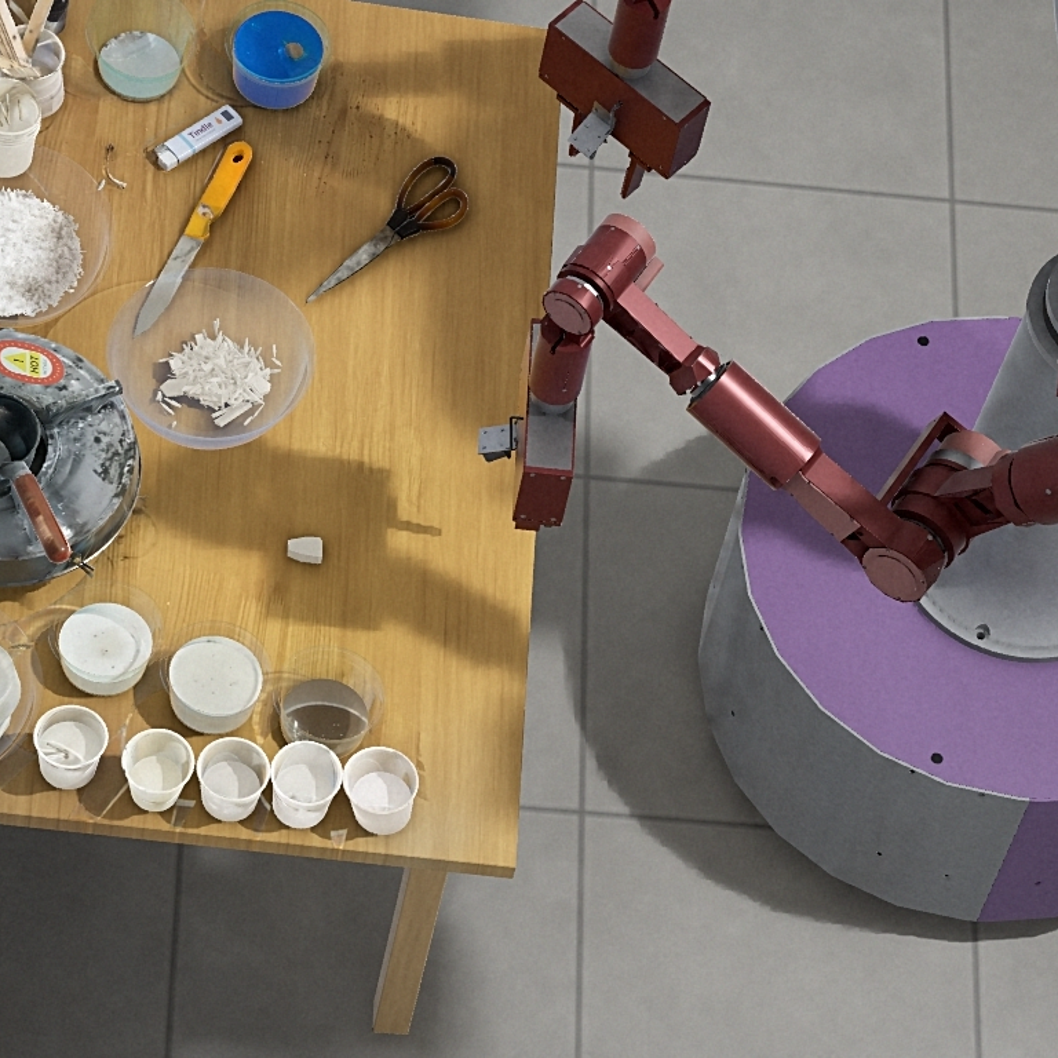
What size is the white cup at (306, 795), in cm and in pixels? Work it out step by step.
Physical size ≈ 7.7 cm
Edge pixels: (306, 741), (306, 827)
Size in pixels = 827 − 741 = 86 px
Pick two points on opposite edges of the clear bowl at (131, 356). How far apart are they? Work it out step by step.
Physical size ≈ 17.8 cm
Edge pixels: (141, 286), (278, 422)
Size in pixels = √((278 − 141)² + (422 − 286)²) = 193 px
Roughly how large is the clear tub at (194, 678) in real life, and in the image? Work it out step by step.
Physical size ≈ 10.0 cm
Edge pixels: (198, 622), (238, 727)
Size in pixels = √((238 − 198)² + (727 − 622)²) = 112 px
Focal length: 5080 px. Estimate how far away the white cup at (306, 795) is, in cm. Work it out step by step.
Distance from the camera = focal length × physical size / size in pixels = 5080 × 7.7 / 86 = 454.8 cm
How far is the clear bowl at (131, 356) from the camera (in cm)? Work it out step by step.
Distance from the camera = focal length × physical size / size in pixels = 5080 × 17.8 / 193 = 468.5 cm
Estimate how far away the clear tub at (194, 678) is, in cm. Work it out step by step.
Distance from the camera = focal length × physical size / size in pixels = 5080 × 10.0 / 112 = 453.6 cm
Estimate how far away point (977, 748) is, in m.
4.86
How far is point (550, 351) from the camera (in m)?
4.33
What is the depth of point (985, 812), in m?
4.87
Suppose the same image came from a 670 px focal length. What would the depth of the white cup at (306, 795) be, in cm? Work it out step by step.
Distance from the camera = focal length × physical size / size in pixels = 670 × 7.7 / 86 = 60.0 cm
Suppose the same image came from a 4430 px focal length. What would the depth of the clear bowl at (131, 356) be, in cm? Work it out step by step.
Distance from the camera = focal length × physical size / size in pixels = 4430 × 17.8 / 193 = 408.6 cm
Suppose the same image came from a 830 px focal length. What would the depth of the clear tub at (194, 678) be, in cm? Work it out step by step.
Distance from the camera = focal length × physical size / size in pixels = 830 × 10.0 / 112 = 74.1 cm
